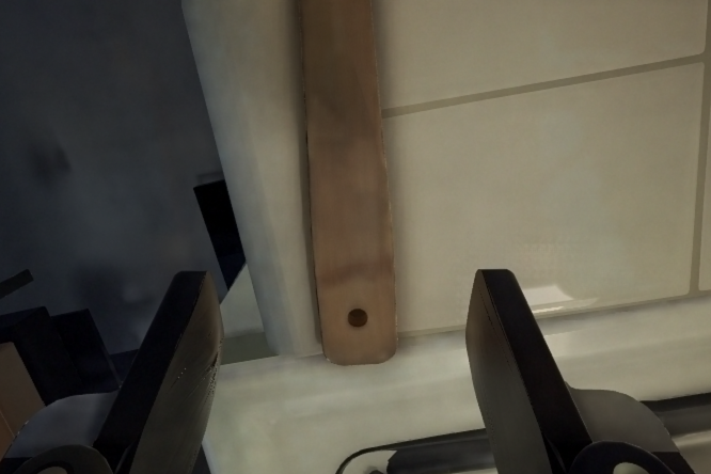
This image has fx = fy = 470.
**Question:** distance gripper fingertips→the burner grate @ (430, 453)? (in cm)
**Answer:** 11.9 cm

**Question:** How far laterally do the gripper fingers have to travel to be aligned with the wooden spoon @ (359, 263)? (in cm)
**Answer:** Right by 0.4 cm

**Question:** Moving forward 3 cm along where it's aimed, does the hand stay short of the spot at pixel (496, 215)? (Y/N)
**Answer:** Y

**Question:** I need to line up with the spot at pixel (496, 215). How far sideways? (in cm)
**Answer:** Right by 5.0 cm

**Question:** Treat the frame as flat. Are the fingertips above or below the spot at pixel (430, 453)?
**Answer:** Above

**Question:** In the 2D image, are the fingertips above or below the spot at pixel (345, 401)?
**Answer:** Above

